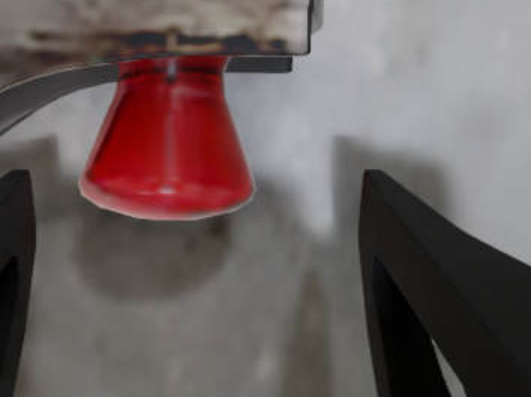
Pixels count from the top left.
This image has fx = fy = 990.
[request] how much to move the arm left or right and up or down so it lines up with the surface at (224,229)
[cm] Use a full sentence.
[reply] You point straight at the surface at (224,229) after moving 0.5 centimeters right and 2.5 centimeters down.
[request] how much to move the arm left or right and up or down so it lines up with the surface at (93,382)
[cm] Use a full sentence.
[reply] You point straight at the surface at (93,382) after moving 2.1 centimeters left and 5.0 centimeters down.
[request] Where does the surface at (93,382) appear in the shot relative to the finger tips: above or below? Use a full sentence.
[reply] In the shot, the surface at (93,382) is below the finger tips.
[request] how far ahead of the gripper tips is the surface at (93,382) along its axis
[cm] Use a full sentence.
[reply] The approach depth from the fingertips to the surface at (93,382) is about 0.8 centimeters.
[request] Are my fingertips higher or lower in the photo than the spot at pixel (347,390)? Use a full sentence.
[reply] The fingertips are higher in the photo.
